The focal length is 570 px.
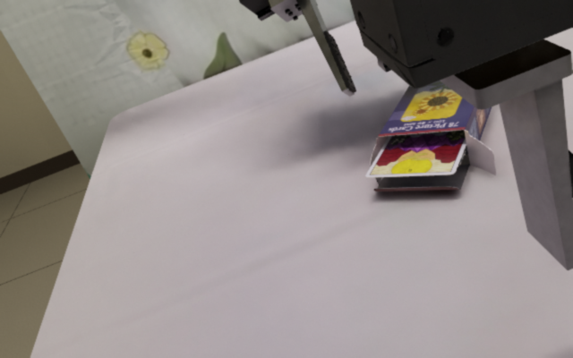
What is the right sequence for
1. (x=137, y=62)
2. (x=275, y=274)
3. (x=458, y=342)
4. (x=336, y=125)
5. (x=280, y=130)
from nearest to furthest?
1. (x=458, y=342)
2. (x=275, y=274)
3. (x=336, y=125)
4. (x=280, y=130)
5. (x=137, y=62)

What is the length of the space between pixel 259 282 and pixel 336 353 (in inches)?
3.25

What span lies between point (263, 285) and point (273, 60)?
44.9 cm

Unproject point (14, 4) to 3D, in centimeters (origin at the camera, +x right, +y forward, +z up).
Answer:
(-32.7, 68.3, 21.1)

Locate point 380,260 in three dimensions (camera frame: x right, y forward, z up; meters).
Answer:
(0.053, 0.320, -0.046)

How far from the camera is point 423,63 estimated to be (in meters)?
0.137

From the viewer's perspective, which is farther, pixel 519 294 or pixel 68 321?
pixel 68 321

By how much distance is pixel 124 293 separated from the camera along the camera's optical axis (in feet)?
1.251

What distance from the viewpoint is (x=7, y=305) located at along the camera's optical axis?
6.416 feet

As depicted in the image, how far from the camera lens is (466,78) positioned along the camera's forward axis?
0.154 metres

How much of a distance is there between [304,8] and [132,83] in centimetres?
41.5

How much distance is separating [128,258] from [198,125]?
22.8 centimetres

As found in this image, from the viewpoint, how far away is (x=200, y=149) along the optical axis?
0.554 meters

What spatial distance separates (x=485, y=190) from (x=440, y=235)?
48mm

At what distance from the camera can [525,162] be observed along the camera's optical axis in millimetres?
185

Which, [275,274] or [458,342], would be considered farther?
[275,274]

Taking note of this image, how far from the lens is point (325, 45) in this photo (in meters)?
0.392

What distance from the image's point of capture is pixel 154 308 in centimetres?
35.5

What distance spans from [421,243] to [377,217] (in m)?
0.043

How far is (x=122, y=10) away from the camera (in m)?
0.707

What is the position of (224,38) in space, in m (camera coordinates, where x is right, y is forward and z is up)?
(-0.082, 0.744, 0.185)

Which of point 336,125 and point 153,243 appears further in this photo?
point 336,125

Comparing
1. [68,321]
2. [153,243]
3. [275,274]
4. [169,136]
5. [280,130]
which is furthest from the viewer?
[169,136]
